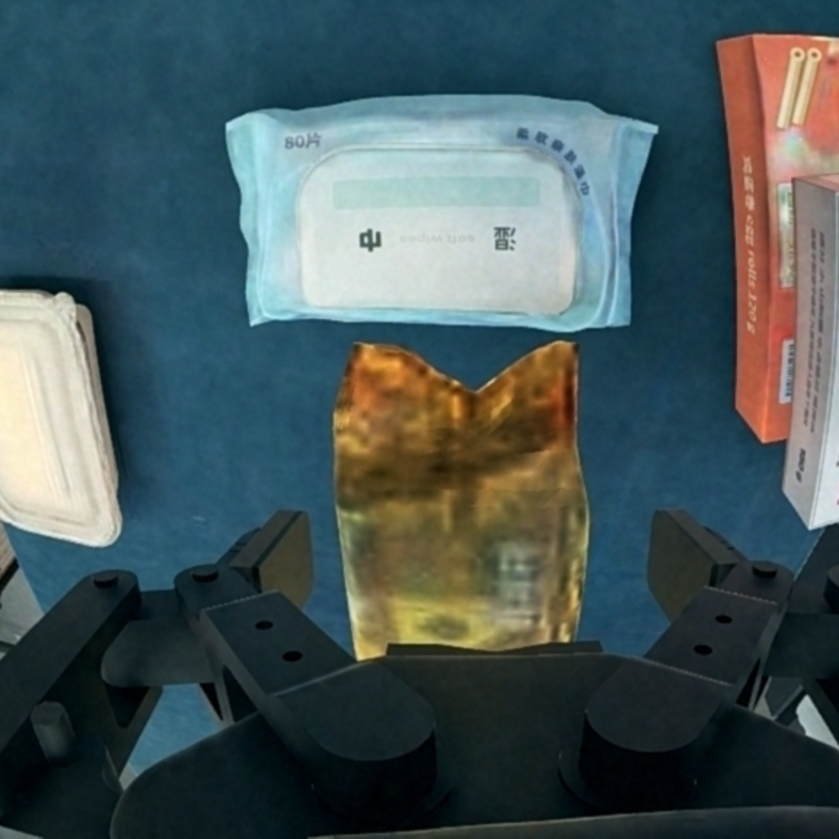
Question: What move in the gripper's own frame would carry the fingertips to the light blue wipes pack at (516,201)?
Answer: 16 millimetres right, 102 millimetres up and 89 millimetres forward to reach the light blue wipes pack at (516,201).

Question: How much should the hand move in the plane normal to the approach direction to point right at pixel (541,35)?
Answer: Go 34 millimetres right and 199 millimetres up.

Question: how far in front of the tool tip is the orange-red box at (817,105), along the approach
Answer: 98 millimetres ahead.

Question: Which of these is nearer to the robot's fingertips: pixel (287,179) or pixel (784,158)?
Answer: It would be pixel (287,179).

